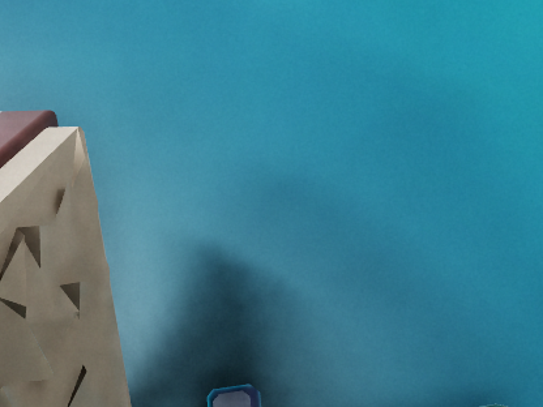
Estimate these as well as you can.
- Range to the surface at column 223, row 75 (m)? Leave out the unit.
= 0.086
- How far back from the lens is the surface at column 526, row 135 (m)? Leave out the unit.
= 0.081
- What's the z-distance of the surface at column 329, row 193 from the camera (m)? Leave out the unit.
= 0.081
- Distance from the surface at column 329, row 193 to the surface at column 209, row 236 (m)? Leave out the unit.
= 0.010
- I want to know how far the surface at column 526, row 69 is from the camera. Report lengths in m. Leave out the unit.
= 0.082
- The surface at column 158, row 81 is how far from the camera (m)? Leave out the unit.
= 0.087
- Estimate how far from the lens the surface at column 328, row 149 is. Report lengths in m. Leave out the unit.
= 0.083
